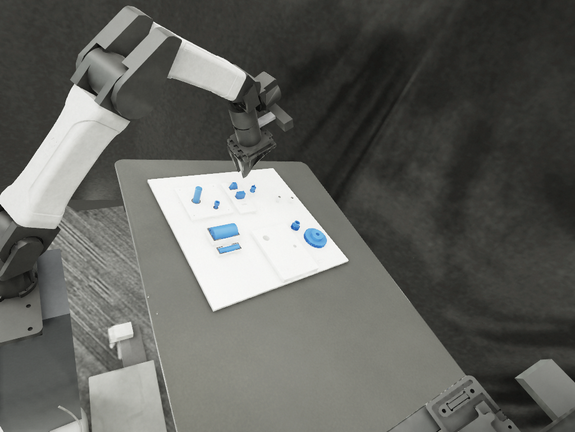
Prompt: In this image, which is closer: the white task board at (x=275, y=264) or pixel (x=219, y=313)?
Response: pixel (x=219, y=313)

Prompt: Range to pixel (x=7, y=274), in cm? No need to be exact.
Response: around 46 cm

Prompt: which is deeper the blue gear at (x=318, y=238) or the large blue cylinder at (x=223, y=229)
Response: the blue gear

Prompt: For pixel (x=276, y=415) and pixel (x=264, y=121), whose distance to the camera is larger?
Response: pixel (x=264, y=121)

